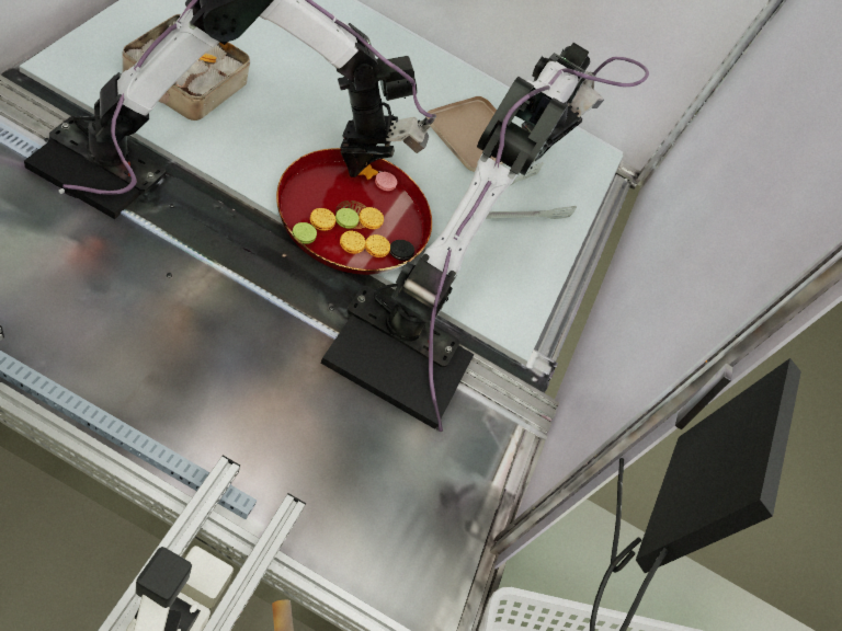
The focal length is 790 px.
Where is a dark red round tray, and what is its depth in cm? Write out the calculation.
Pixel: (309, 188)
Edge pixels: (276, 194), (431, 231)
Span in the image = √((431 - 276)² + (231 - 194)²) = 159 px
True span ≈ 30.5 cm
Distance = focal length × true span / span in the image = 790 × 30.5 / 159 = 151.5 cm
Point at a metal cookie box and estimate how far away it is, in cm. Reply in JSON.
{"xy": [193, 109], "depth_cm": 151.4}
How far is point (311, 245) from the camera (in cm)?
145.1
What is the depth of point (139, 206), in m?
1.387
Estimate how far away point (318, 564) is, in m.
1.143
